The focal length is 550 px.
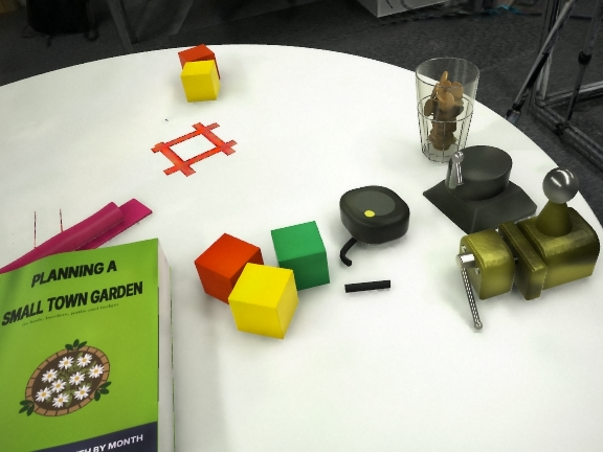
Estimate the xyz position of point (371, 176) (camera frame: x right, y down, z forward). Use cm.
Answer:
(9.2, -6.6, 71.6)

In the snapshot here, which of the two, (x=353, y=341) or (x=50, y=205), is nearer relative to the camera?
(x=353, y=341)

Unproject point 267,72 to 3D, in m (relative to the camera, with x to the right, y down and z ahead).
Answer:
(-0.061, -0.274, 0.977)

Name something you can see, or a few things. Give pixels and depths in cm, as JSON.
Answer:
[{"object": "yellow cube", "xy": [275, 298], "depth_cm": 51.3}]

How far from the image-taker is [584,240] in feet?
1.705

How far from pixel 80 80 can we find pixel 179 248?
1.845ft

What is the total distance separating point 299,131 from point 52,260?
1.291ft

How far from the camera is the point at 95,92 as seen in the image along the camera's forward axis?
3.266ft

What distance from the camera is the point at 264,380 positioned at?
506 millimetres

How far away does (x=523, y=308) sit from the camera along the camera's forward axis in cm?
53.0

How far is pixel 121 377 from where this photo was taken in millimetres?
473

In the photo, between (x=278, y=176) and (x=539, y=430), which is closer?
(x=539, y=430)

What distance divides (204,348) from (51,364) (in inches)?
5.34

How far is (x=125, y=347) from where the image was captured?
496 mm

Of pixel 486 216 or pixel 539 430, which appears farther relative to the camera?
pixel 486 216

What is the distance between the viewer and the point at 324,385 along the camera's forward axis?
0.494 metres

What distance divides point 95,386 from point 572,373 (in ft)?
1.354

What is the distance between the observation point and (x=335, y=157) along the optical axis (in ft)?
2.486
